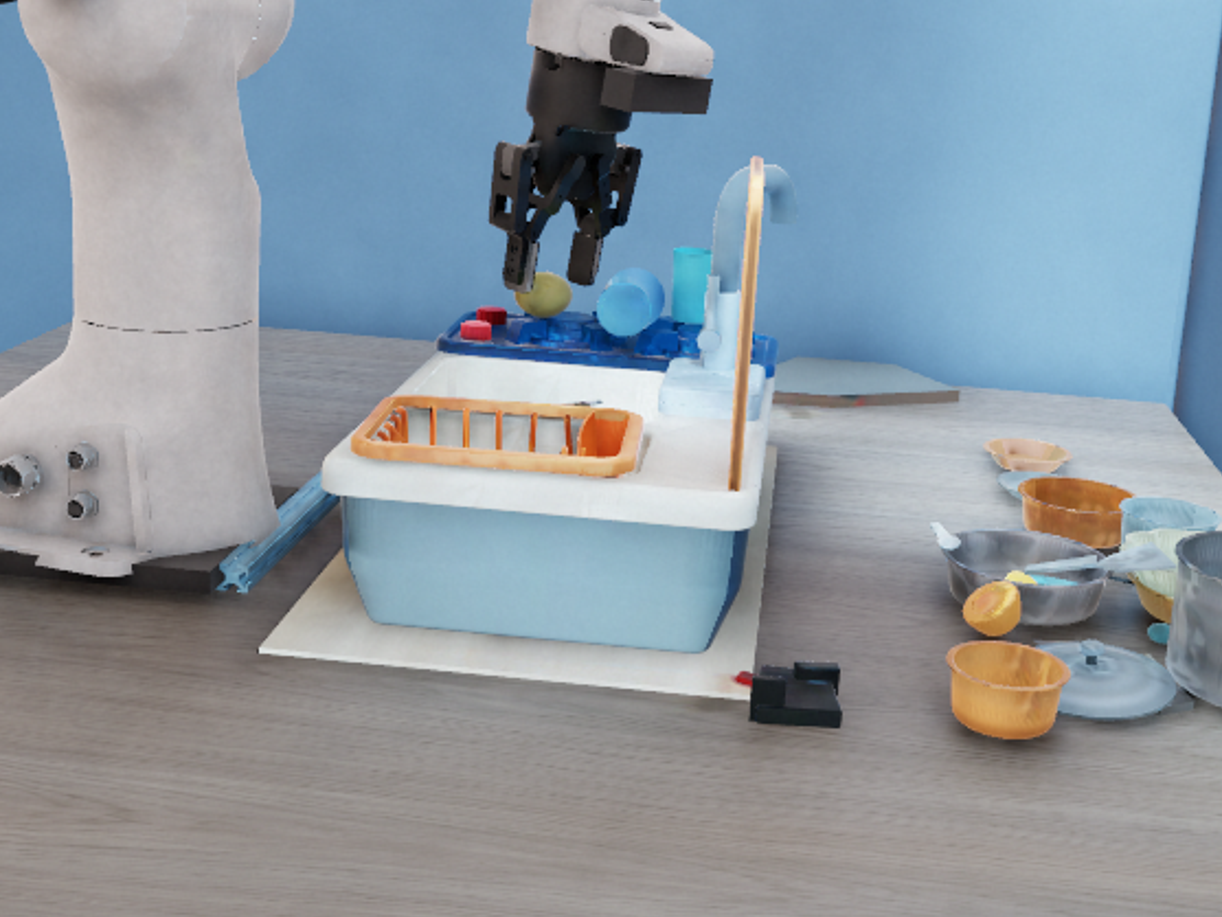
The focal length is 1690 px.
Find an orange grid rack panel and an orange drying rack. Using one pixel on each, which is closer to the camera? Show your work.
Orange grid rack panel: at (738, 428), depth ≈ 91.5 cm
Orange drying rack: at (604, 439), depth ≈ 103.6 cm
Depths: 91.5 < 103.6
Closer: orange grid rack panel
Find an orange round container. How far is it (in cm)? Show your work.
Location: (1016, 703)
Edge pixels: (952, 689), (1061, 689)
Apparent size = 1061 - 952 = 109 px
True size ≈ 5.7 cm
Distance = focal length × true size / apparent size = 1690 × 5.7 / 109 = 88.4 cm
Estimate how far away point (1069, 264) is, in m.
1.67
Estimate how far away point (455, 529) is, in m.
0.94
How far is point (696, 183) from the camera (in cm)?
168.5
